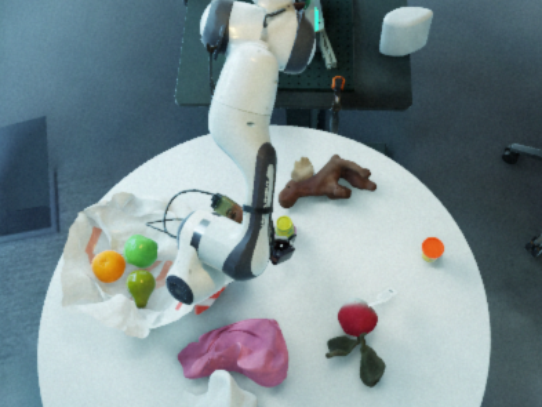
* **real distance the plush radish near (353,311) to the brown toy near (330,186) (feet):** 1
* **nearer of the white block near (410,37) and the plush radish near (353,311):** plush radish
* **sensor-to-brown toy near (330,186) distance (feet):** 5
